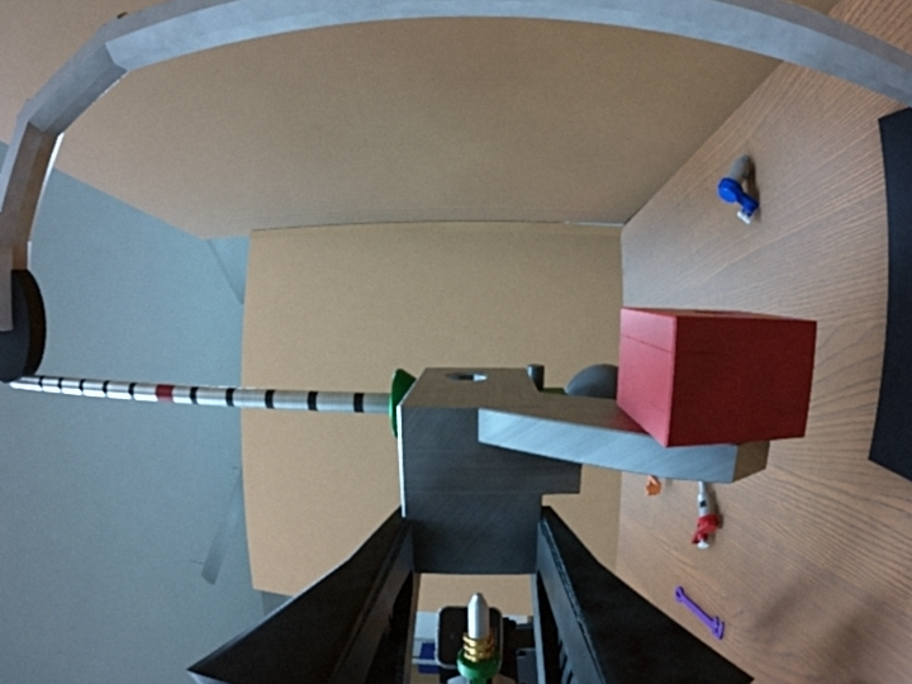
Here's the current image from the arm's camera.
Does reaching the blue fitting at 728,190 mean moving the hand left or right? Right.
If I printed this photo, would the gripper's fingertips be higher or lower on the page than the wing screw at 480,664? Higher.
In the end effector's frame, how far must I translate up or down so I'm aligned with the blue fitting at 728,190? Up by 5.8 cm.
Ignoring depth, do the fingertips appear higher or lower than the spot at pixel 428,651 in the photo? Higher.
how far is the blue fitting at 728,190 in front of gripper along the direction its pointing 35.3 cm.
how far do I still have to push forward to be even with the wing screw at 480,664 2.9 cm.
